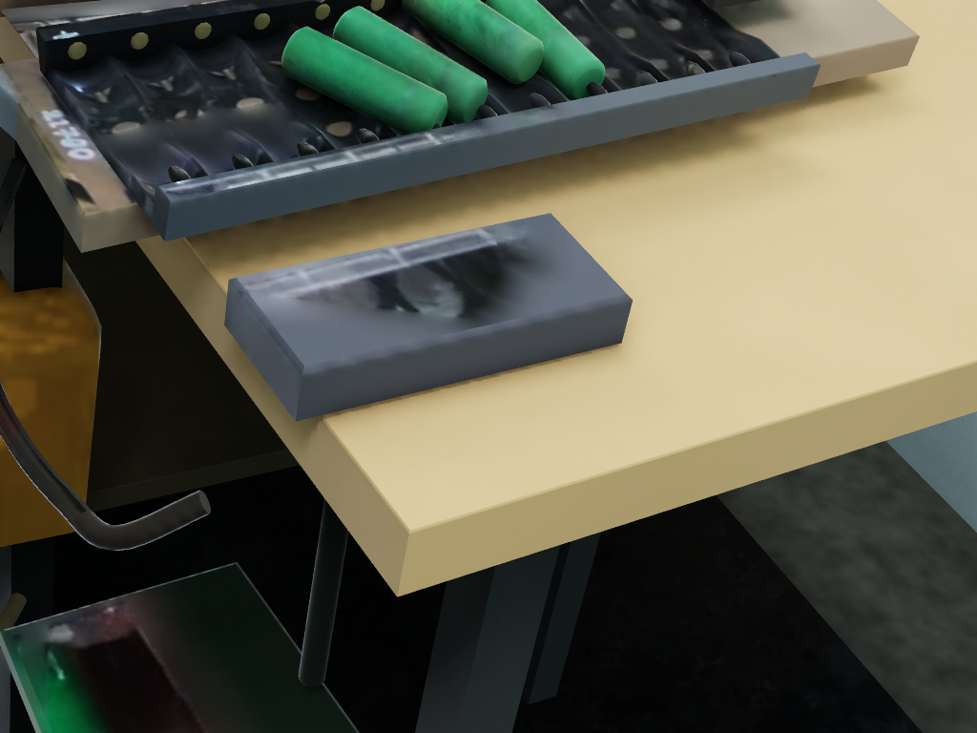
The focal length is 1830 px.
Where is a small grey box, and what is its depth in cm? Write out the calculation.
Pixel: (550, 302)
Opposite edges: (245, 353), (611, 277)
Apparent span = √((611 - 245)² + (353 - 277)²) = 374 px
Real span ≈ 13.2 cm
Depth = focal length × real span / apparent span = 1830 × 13.2 / 374 = 64.6 cm
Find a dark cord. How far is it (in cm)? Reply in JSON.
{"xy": [64, 492], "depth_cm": 62.1}
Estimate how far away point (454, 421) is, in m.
0.599
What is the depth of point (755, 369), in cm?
64.9
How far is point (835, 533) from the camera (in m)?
1.738
